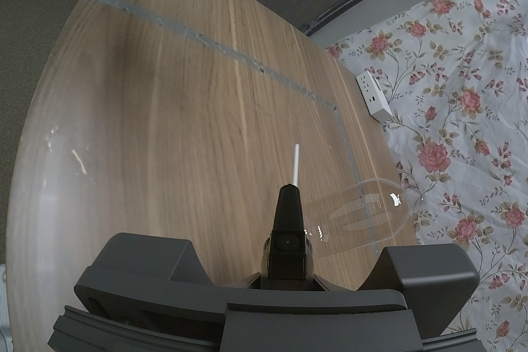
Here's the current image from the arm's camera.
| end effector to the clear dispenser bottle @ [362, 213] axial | 8 cm |
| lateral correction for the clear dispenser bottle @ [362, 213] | Right |
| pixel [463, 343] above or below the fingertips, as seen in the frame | Below |
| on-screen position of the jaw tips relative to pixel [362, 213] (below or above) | Below |
